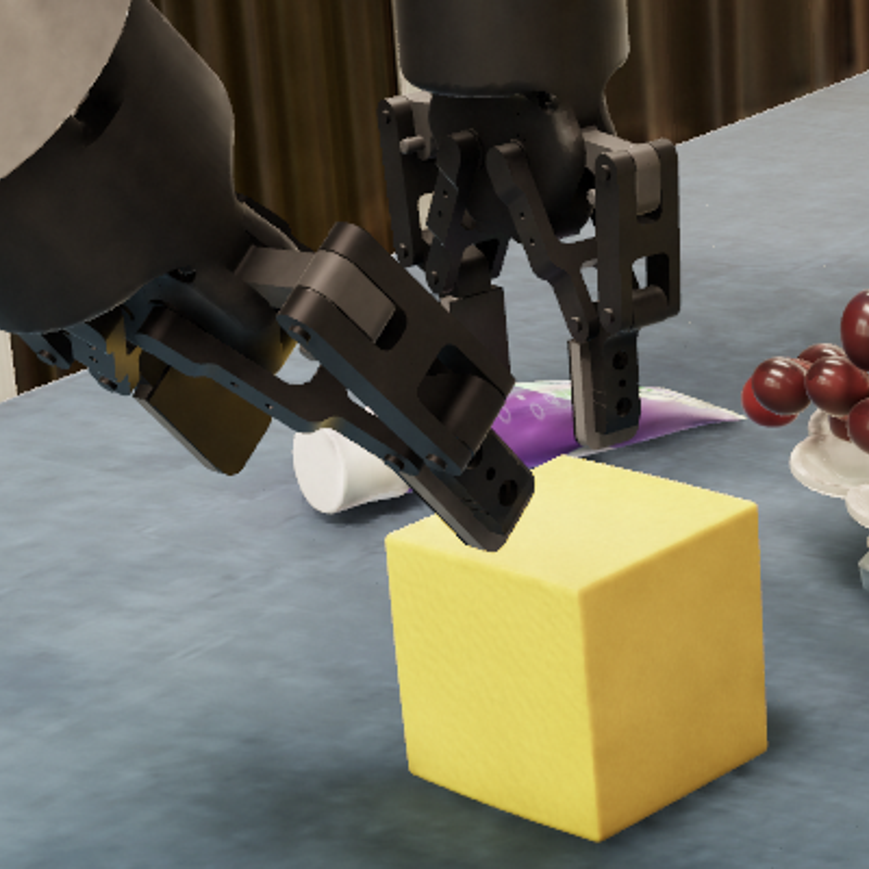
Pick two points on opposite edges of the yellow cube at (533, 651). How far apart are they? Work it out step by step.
True span ≈ 9.6 cm
Edges: (397, 659), (762, 639)
Span in pixels = √((762 - 397)² + (659 - 639)²) = 366 px
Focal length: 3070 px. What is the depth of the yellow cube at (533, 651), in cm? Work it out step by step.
Depth = focal length × true span / span in pixels = 3070 × 9.6 / 366 = 80.5 cm
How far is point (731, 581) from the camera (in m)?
0.795
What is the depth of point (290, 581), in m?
0.964
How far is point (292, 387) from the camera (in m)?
0.672
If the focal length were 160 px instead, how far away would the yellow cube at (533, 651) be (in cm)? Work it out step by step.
Depth = focal length × true span / span in pixels = 160 × 9.6 / 366 = 4.2 cm
